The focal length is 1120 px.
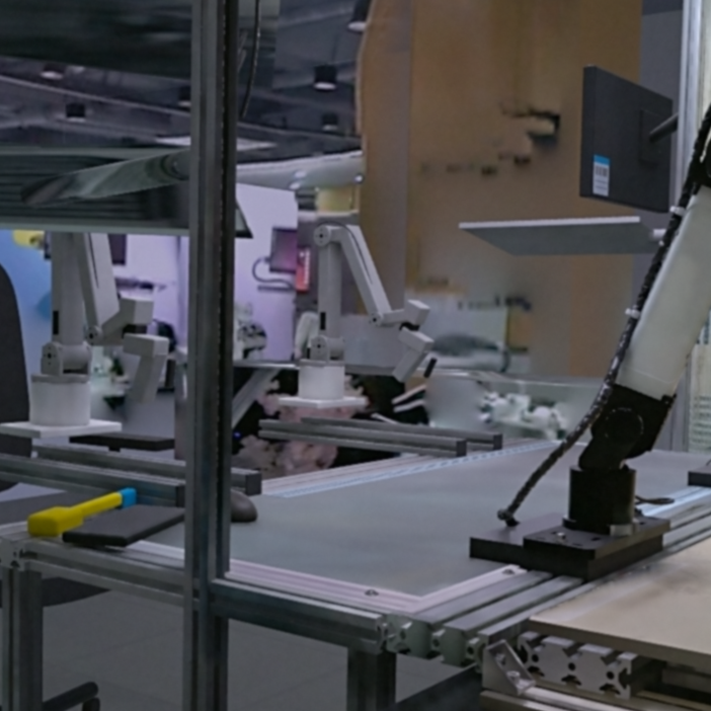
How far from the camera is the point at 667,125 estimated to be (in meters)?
2.12

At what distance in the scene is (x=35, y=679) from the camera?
1.17 meters

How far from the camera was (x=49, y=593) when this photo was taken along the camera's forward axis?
6.852 ft

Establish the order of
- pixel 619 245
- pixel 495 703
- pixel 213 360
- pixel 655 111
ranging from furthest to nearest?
pixel 655 111 → pixel 619 245 → pixel 213 360 → pixel 495 703

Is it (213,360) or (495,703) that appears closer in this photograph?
(495,703)

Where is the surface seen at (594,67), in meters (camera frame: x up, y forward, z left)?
(0.524, 2.077, -0.432)

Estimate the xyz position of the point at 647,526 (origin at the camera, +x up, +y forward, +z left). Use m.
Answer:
(-0.169, 1.121, -0.288)

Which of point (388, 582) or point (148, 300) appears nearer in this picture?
point (388, 582)

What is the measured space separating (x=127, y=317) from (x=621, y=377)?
0.66 meters

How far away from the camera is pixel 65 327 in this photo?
1515 millimetres

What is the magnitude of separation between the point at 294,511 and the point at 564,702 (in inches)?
21.20

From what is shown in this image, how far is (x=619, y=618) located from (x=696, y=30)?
1.35 m

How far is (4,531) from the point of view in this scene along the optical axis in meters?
1.17

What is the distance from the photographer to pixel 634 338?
1063mm

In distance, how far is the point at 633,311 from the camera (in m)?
1.07

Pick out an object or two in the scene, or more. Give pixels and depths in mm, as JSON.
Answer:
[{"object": "black rectangular slab", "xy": [110, 526], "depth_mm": 1131}]

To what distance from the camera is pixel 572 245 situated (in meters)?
2.18

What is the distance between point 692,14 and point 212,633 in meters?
1.46
